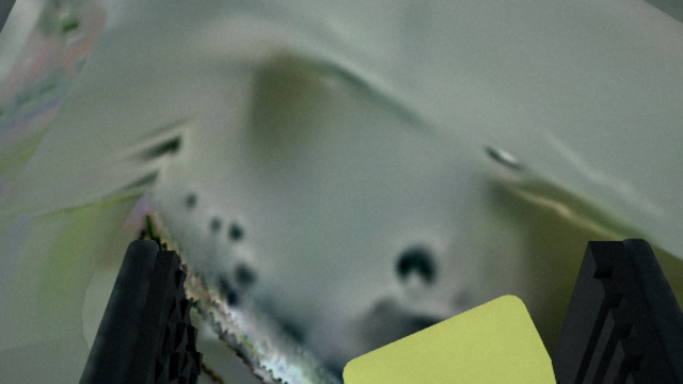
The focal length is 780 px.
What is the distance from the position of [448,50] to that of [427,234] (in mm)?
66

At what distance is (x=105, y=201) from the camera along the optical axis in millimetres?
258

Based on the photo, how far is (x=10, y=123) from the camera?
18.9cm

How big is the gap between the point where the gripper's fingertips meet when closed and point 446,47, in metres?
0.133

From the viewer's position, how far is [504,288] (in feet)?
0.823

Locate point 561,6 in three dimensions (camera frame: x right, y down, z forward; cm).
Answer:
(4.7, -4.0, 16.8)

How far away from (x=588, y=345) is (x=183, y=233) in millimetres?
198

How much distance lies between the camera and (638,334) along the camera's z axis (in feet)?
0.268

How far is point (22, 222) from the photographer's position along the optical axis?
223mm

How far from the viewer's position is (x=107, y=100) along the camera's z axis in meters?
0.230

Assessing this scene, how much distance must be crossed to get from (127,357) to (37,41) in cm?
12.3

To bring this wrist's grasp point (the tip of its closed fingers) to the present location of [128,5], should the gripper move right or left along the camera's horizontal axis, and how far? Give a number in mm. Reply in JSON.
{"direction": "left", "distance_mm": 64}

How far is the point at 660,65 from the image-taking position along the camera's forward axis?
0.544 ft

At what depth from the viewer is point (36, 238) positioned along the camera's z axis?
0.765 feet

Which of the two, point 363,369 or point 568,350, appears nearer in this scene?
point 568,350

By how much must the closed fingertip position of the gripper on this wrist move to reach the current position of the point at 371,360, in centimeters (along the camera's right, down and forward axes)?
(0.3, 3.5, 13.3)

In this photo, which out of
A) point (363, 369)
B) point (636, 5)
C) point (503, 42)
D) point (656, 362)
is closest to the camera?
point (656, 362)

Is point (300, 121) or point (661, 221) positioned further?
point (300, 121)

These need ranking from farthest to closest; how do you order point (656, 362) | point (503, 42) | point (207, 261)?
point (207, 261) > point (503, 42) > point (656, 362)

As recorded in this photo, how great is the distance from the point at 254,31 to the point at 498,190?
101 mm

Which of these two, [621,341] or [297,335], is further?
[297,335]

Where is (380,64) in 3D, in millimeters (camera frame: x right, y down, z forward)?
(12, -40, 247)

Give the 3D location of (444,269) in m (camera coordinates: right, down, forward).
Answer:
(0.033, 0.025, 0.250)

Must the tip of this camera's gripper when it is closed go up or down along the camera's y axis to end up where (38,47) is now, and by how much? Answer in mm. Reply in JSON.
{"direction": "up", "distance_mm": 48}

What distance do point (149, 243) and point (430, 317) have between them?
16.2cm

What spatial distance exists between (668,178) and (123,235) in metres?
0.178

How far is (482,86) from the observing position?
22.5 cm
